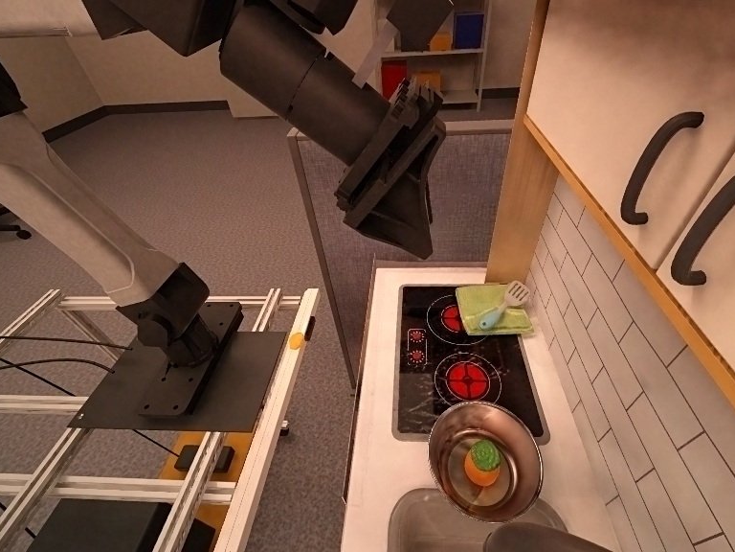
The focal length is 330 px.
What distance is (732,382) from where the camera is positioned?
0.434 feet

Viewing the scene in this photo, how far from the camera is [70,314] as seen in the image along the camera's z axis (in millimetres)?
728

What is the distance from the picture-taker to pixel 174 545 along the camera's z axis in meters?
0.364

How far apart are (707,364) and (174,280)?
0.500 meters

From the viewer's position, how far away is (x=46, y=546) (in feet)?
2.090

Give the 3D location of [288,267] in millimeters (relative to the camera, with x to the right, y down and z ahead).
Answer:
(-388, -42, 1713)

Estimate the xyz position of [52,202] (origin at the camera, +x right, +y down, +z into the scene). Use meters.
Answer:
(-0.295, -0.069, 0.337)

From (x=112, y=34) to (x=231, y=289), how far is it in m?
1.515

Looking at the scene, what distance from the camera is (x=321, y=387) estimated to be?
1.192m

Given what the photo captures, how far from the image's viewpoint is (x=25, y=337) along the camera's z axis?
0.552 meters

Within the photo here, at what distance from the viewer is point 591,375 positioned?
359 mm

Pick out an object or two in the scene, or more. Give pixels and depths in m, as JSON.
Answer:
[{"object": "green folded cloth", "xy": [482, 304], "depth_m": 0.544}, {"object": "metal pot", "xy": [521, 445], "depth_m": 0.365}, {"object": "carrot", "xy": [480, 454], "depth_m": 0.342}]

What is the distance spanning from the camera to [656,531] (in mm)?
260

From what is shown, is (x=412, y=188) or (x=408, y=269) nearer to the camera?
(x=412, y=188)

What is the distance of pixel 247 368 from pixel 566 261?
480mm

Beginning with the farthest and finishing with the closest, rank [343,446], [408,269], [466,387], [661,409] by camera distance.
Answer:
[343,446] → [408,269] → [466,387] → [661,409]

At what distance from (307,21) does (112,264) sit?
1.067ft

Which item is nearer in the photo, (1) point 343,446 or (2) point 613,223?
(2) point 613,223
